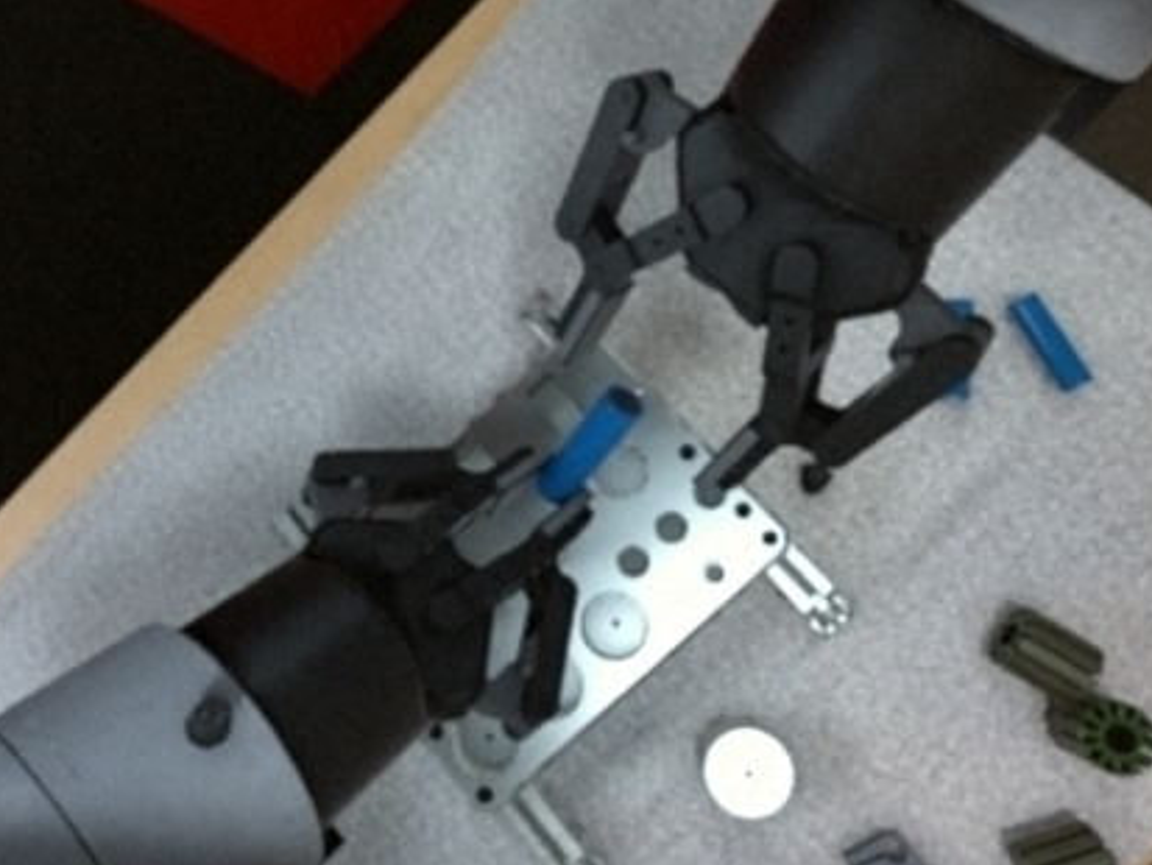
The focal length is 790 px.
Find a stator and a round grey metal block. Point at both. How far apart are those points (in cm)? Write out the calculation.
Stator: at (1080, 735), depth ≈ 42.7 cm
Round grey metal block: at (760, 774), depth ≈ 45.9 cm
Offset in the image plane ≈ 16.7 cm
Depth offset = 45.9 - 42.7 = 3.2 cm
Distance = √(offset in the image plane² + depth offset²) = √(16.7² + 3.2²) = 17.0 cm
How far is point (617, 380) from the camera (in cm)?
47.4
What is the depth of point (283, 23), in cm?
89.2
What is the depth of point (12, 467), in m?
1.094
